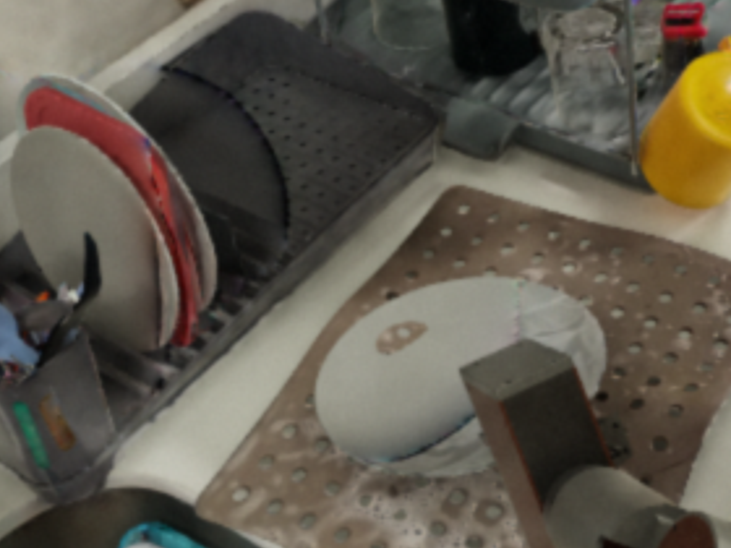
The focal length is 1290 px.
Tell me the distance between the camera and the brown perforated mat seen at (468, 520). Measure in cm. A rough figure will do. Somewhere near 83 centimeters.
Tell me the distance between the camera and pixel (640, 408). Measure in cm. A rough figure will do. Somewhere near 86 centimeters.
Tell me the distance between the camera and pixel (554, 361). Measure in cm. A rough figure will do. Somewhere near 65 centimeters.
